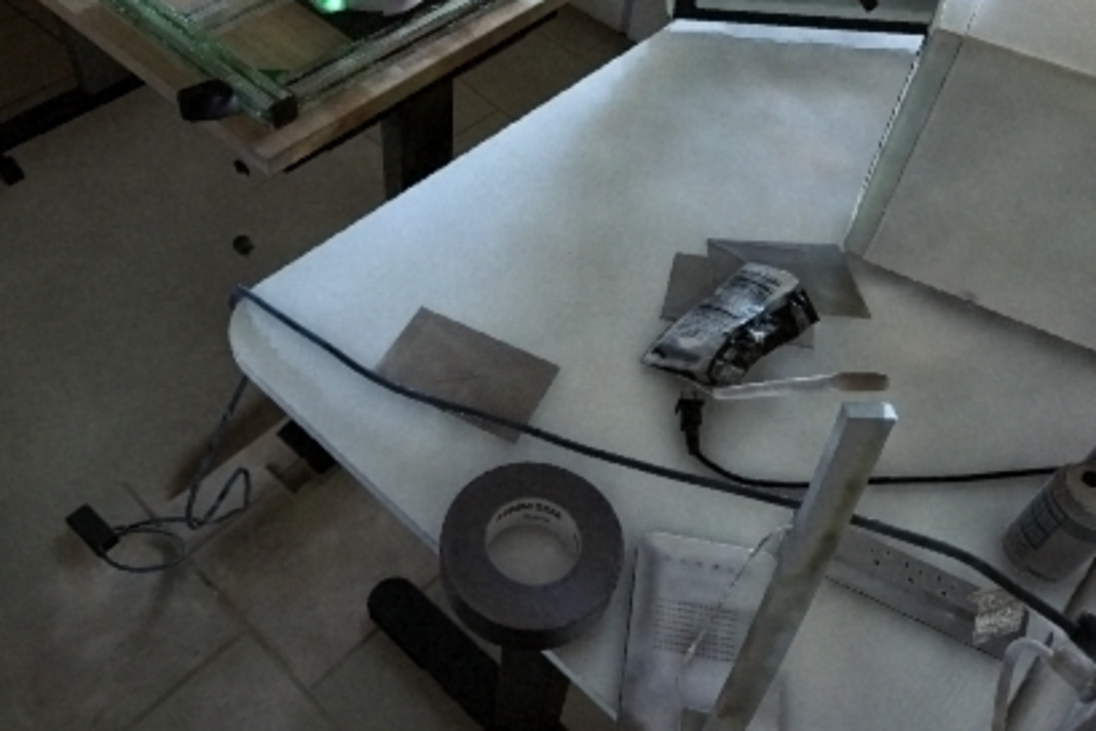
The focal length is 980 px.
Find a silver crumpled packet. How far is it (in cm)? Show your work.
Pixel: (703, 354)
Endpoints: (677, 375), (799, 278)
Apparent size = √((799 - 677)² + (375 - 278)²) = 156 px
True size ≈ 16.4 cm
Depth = focal length · true size / apparent size = 980 · 16.4 / 156 = 103.0 cm
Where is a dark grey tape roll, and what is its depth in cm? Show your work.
Pixel: (464, 569)
Endpoints: (531, 463), (531, 650)
Apparent size = 650 - 463 = 187 px
True size ≈ 15.9 cm
Depth = focal length · true size / apparent size = 980 · 15.9 / 187 = 83.3 cm
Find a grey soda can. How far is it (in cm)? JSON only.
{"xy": [1070, 536], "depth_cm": 82.5}
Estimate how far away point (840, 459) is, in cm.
54.2
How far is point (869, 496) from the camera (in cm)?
93.8
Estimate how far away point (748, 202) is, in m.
1.20
